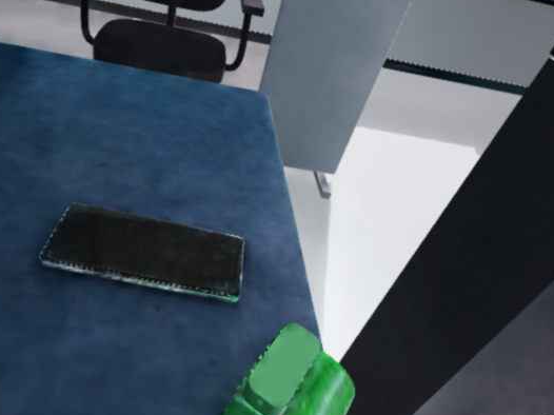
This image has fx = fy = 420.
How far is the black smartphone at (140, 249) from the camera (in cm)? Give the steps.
True span: about 16.0 cm
Edges: (52, 232), (242, 269)
Span in pixels = sqrt((242 - 52)^2 + (269 - 232)^2) = 194 px
Distance = focal length * true span / span in pixels = 420 * 16.0 / 194 = 34.6 cm
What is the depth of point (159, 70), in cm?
139.5
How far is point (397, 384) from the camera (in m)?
0.468
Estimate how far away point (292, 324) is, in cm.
26.5
